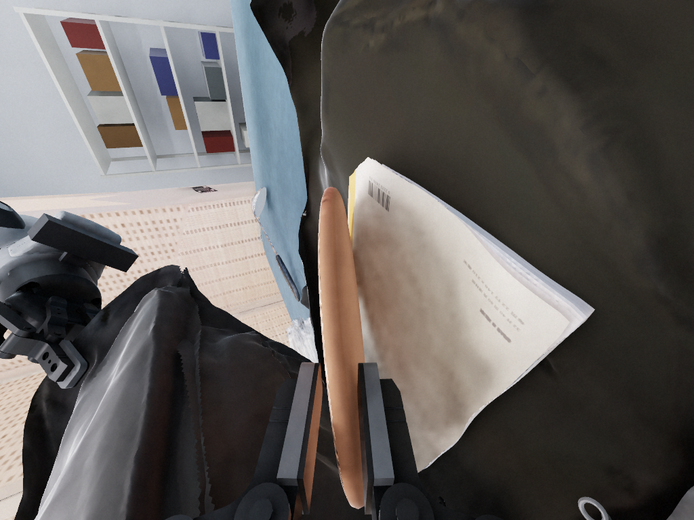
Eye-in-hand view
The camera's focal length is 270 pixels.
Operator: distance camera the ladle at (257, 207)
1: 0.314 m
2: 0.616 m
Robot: 2
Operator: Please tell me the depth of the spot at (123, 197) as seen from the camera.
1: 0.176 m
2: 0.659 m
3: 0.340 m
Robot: 2
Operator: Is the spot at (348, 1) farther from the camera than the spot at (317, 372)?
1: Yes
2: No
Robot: 1
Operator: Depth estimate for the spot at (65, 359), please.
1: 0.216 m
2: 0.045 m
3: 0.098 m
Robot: 1
